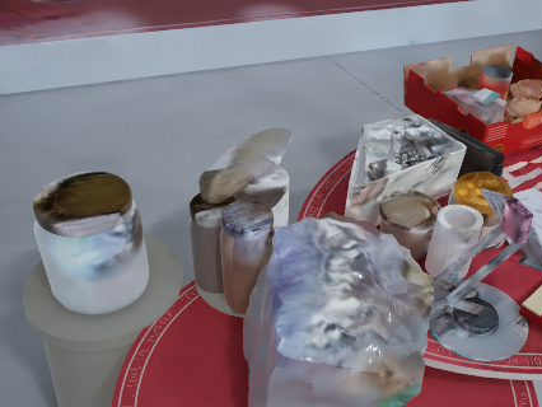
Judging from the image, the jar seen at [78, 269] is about 21.6 cm long.
